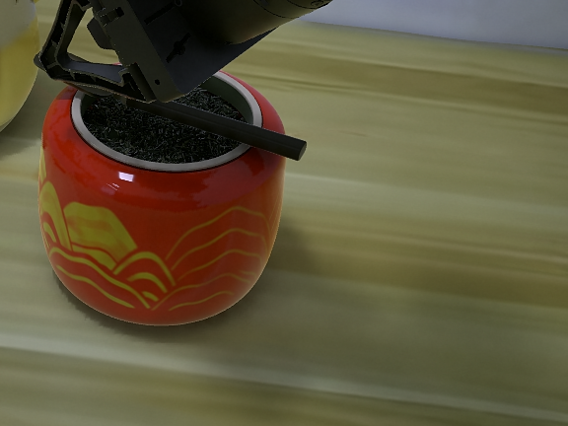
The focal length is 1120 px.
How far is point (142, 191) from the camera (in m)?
0.52
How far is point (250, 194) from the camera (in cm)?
53.4
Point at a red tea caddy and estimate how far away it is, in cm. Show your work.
Pixel: (122, 261)
Edge pixels: (38, 184), (268, 260)
Span in pixels = sqrt((268 - 38)^2 + (260 - 184)^2) = 242 px
True span: about 12.2 cm
Distance = focal length * true span / span in pixels = 1120 * 12.2 / 242 = 56.5 cm
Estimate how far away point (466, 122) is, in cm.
74.8
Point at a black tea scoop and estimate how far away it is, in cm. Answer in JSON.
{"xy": [262, 138], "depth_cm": 53.3}
